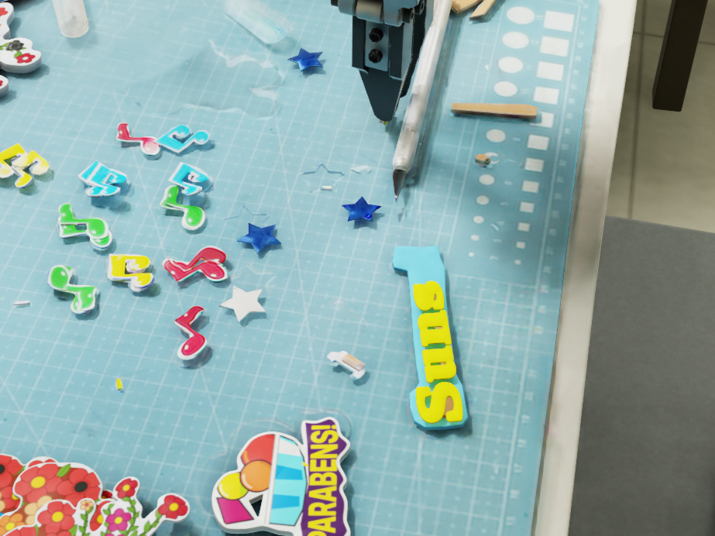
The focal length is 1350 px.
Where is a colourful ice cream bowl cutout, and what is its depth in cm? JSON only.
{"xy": [263, 466], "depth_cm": 42.9}
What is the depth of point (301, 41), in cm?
59.6
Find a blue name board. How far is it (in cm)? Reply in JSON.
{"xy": [425, 276], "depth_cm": 49.6}
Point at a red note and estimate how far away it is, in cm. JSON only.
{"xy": [183, 353], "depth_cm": 46.0}
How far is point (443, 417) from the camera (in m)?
0.45
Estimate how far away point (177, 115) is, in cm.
55.3
